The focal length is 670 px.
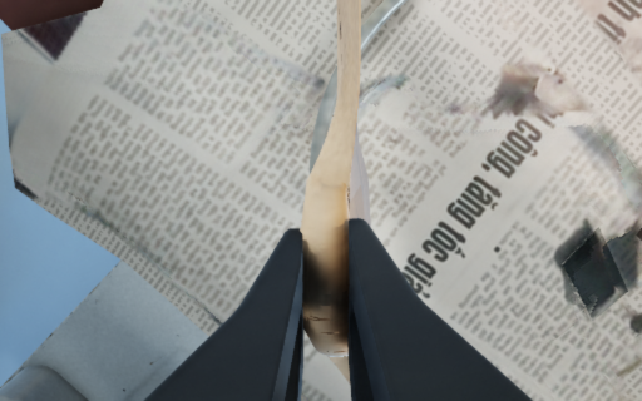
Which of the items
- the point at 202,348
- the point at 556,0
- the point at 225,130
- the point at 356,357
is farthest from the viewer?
the point at 225,130

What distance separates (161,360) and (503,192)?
2.814ft

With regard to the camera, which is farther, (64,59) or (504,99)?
(64,59)

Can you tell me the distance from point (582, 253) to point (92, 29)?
0.825 feet

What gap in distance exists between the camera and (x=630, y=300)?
31.4 centimetres

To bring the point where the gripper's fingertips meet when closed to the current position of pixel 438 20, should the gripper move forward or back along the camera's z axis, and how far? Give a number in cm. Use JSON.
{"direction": "forward", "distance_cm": 15.9}

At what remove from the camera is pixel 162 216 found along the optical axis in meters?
0.34

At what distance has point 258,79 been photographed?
0.992ft

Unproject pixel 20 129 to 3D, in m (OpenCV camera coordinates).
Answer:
(-0.154, -0.036, 0.342)

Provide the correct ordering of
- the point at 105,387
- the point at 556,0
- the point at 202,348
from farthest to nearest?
the point at 105,387, the point at 556,0, the point at 202,348

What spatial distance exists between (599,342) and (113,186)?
251 mm

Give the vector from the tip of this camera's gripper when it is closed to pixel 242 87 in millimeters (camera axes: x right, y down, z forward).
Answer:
(-37, -61, 176)

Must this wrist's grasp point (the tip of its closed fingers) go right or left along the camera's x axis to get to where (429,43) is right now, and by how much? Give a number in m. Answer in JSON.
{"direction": "right", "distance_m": 0.046}

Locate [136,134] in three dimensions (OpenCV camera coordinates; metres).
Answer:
(-0.090, -0.032, 0.326)

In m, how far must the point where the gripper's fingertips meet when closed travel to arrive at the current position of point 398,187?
0.18

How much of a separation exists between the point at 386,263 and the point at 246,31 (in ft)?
0.72

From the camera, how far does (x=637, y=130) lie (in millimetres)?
298

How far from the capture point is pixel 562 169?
302 millimetres

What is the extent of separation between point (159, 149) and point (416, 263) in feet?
0.44

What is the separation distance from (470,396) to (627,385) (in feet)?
0.97

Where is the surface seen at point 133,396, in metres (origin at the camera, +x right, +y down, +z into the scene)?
(-0.300, 0.314, 1.069)

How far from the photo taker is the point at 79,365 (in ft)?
3.49

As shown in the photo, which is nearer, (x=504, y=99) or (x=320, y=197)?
(x=320, y=197)

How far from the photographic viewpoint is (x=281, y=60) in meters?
0.30

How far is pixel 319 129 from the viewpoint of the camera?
0.961ft

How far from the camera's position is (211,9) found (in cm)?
29.9

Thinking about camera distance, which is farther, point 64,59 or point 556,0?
point 64,59
